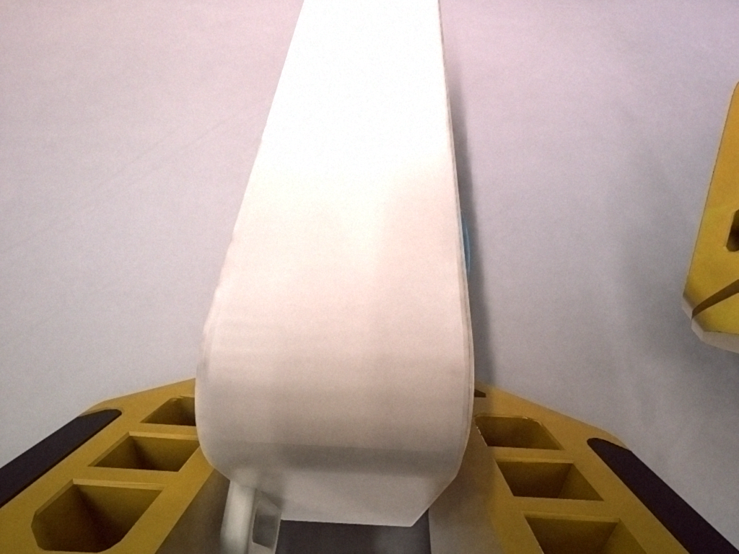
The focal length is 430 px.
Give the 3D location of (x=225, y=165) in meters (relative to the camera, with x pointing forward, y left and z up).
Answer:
(0.166, 0.055, 0.043)

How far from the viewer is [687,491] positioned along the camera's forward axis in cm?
10.5

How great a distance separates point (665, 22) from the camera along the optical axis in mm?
220

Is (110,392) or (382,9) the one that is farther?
(110,392)

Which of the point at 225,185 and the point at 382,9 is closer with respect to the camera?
the point at 382,9

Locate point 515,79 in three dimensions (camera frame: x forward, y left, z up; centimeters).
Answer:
(19.4, -6.6, 8.9)

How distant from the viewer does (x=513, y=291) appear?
135mm

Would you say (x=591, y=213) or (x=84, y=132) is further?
(x=84, y=132)

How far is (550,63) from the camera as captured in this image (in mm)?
201

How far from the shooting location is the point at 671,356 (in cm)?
12.4

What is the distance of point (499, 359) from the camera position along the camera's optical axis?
0.405 feet

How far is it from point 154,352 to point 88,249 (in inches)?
1.92

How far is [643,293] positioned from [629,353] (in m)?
0.022

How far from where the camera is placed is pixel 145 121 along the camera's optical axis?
0.180 metres

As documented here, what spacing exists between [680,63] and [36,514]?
0.878 feet

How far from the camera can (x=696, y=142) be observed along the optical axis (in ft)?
0.563

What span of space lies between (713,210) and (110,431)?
0.324 feet
